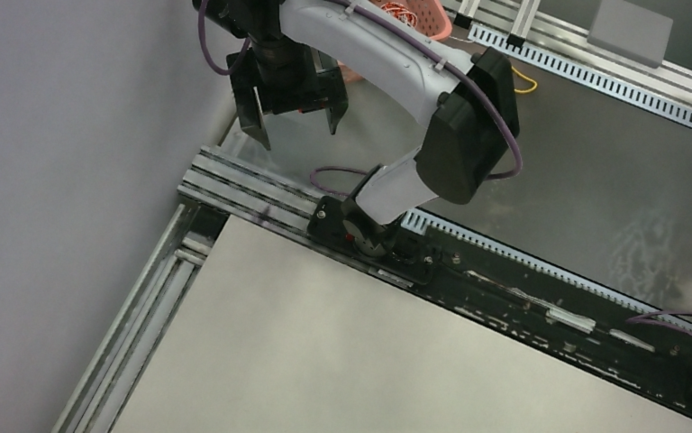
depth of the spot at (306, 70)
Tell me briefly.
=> Roughly 29.6 in from the viewpoint.
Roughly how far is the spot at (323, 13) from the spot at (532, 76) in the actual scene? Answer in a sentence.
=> They're about 26.1 in apart.
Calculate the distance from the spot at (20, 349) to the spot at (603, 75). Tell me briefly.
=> Best guess: 39.8 in.
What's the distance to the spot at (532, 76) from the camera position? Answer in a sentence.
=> It's 44.6 in away.
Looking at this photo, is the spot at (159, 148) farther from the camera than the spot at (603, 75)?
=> nope
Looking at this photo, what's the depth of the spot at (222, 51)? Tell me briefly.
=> 37.6 in or so.
